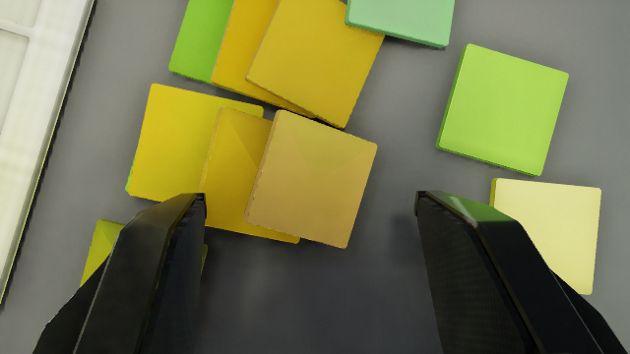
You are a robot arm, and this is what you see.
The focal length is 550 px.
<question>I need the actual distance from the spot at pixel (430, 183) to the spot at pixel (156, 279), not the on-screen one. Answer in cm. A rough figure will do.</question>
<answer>About 8 cm, straight-line.</answer>
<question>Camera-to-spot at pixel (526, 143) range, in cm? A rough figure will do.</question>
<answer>I'd say 13 cm.</answer>
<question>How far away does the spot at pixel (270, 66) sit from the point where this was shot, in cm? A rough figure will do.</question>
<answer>12 cm.</answer>
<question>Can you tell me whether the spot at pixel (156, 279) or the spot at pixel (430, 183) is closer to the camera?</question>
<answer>The spot at pixel (156, 279).</answer>
